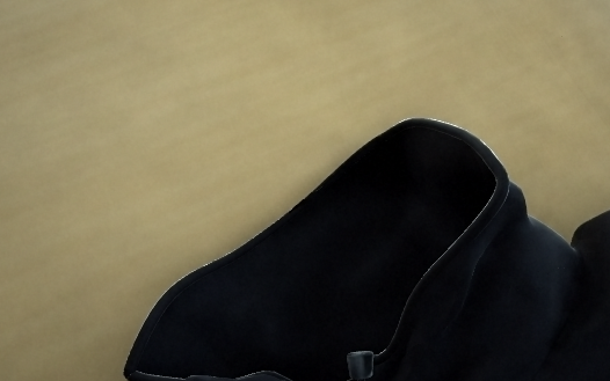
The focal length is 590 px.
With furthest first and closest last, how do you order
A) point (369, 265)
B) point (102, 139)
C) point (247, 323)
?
point (102, 139)
point (369, 265)
point (247, 323)

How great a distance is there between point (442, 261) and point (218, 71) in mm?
178

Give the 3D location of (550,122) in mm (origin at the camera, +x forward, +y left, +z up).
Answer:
(298, -125, 35)

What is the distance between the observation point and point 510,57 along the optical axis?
318 mm

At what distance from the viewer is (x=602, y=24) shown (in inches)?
12.93

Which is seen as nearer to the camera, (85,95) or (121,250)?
(121,250)

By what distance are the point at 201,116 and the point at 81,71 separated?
0.232 ft

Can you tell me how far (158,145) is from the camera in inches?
11.61

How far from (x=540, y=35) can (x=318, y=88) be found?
0.129 meters

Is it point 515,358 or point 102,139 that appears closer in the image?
point 515,358

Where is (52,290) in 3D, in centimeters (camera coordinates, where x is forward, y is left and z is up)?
(26.1, 10.9, -4.3)

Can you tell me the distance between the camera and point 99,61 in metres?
0.320

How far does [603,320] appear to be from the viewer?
7.64 inches

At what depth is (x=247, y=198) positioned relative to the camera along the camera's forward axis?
0.920ft

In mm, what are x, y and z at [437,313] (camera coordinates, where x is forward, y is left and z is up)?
(193, -44, -40)

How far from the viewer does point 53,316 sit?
0.256 meters

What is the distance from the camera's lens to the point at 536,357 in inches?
7.65

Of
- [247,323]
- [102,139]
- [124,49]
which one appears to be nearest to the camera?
[247,323]

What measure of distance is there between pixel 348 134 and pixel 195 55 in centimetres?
9.5

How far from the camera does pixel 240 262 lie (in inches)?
9.69

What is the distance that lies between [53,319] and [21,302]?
0.017 meters

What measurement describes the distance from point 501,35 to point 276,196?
15.8 cm
